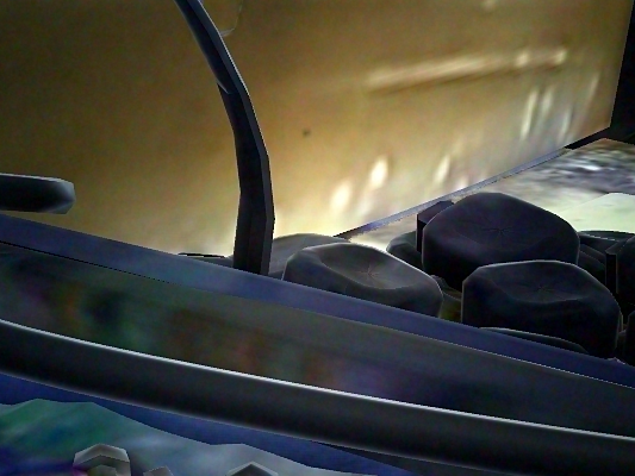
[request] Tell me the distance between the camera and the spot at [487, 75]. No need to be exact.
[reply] 45 centimetres, roughly.
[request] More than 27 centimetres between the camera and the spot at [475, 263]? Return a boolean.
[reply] True
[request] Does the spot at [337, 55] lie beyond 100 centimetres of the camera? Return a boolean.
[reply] False
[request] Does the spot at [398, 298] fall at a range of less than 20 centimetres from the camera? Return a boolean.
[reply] False
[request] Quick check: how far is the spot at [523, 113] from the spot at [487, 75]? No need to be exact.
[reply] Approximately 2 centimetres.
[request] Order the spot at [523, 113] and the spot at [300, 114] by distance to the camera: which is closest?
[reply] Going with the spot at [300, 114].
